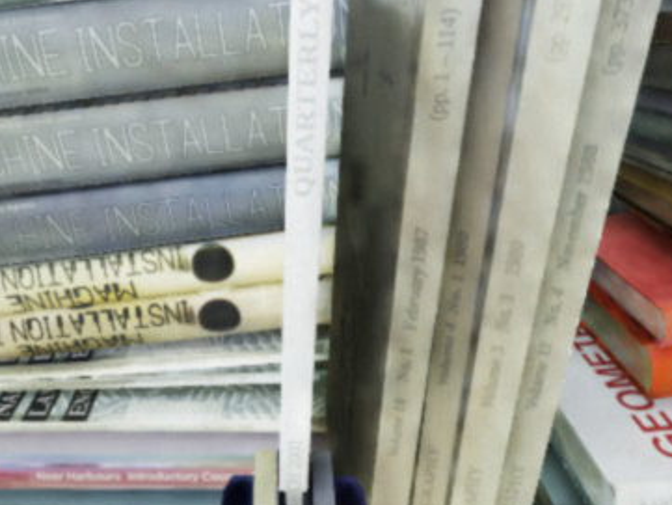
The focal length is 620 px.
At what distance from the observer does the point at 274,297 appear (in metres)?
0.338

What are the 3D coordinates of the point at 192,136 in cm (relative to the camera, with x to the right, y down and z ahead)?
(-7.0, -5.6, 29.7)

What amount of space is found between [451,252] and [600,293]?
0.338m

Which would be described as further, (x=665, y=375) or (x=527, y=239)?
(x=665, y=375)

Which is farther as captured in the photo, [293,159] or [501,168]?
[501,168]

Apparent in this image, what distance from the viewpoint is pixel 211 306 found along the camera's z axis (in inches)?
13.23

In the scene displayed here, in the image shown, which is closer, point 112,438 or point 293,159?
point 293,159

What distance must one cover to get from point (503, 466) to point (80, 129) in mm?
239

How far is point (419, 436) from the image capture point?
160 mm

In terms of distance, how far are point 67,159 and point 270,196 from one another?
10.2 centimetres

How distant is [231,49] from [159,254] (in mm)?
114

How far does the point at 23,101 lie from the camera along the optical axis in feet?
0.928

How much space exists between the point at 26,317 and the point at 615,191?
404mm

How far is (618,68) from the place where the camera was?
12.6 centimetres

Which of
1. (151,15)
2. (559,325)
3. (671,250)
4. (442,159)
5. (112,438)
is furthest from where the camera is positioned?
(671,250)

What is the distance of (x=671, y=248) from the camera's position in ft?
1.397

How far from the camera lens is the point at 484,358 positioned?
5.77 inches

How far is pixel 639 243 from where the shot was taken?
0.440 m

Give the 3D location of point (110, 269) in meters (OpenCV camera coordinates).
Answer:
(-0.122, 0.009, 0.326)

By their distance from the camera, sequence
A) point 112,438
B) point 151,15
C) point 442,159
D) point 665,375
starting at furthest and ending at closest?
point 665,375 → point 112,438 → point 151,15 → point 442,159

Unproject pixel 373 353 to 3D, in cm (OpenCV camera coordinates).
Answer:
(0.9, 2.7, 16.5)

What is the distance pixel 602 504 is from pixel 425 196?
294 mm

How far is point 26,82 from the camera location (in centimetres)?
27.7
